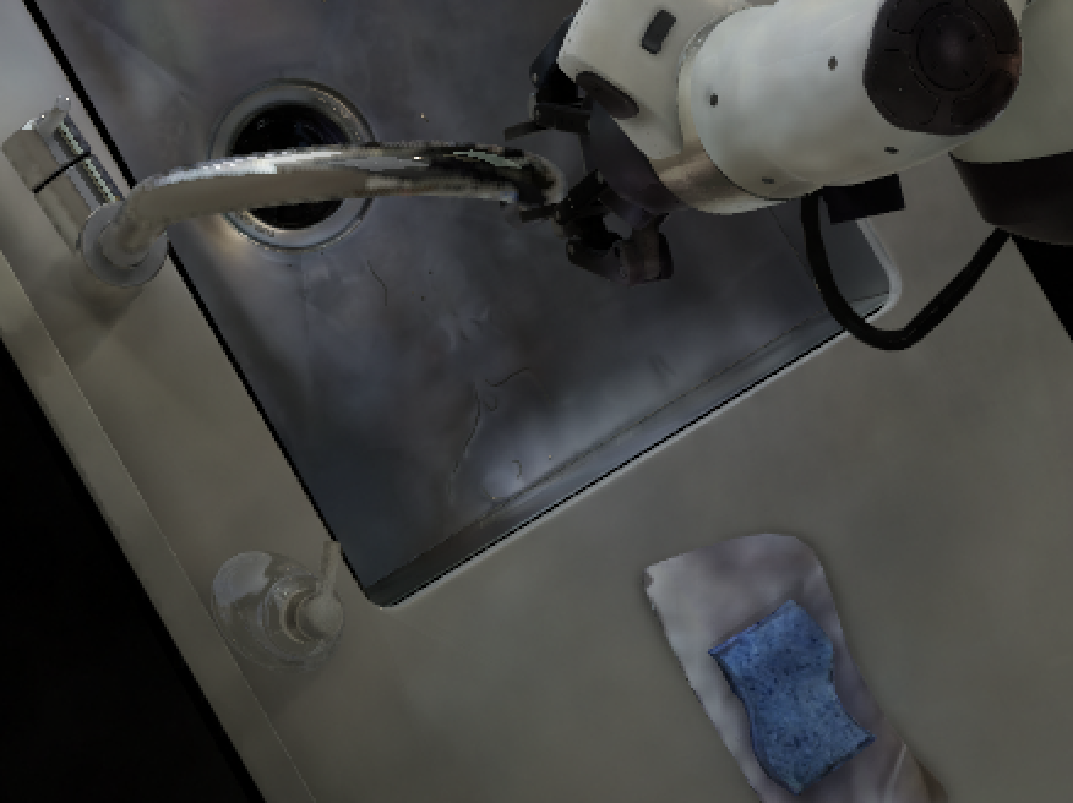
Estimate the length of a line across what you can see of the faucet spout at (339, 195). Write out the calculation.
True size: about 24.2 cm
Edges: (112, 218), (563, 173)
Size in pixels = sqrt((563 - 112)^2 + (218 - 173)^2) = 453 px
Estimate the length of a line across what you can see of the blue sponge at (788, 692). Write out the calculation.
True size: about 10.3 cm
Edges: (757, 624), (827, 773)
Size in pixels = sqrt((827 - 757)^2 + (773 - 624)^2) = 165 px
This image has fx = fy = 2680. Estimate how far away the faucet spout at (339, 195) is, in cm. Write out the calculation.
Depth = focal length * true size / size in pixels = 2680 * 24.2 / 453 = 143.2 cm
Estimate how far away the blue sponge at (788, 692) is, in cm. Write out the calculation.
Depth = focal length * true size / size in pixels = 2680 * 10.3 / 165 = 167.3 cm
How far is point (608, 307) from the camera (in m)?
1.910
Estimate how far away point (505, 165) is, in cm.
136.2
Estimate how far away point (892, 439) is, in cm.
176.2
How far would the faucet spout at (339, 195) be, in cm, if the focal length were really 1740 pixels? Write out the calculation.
Depth = focal length * true size / size in pixels = 1740 * 24.2 / 453 = 93.0 cm
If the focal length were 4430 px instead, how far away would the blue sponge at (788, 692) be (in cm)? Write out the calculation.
Depth = focal length * true size / size in pixels = 4430 * 10.3 / 165 = 276.5 cm
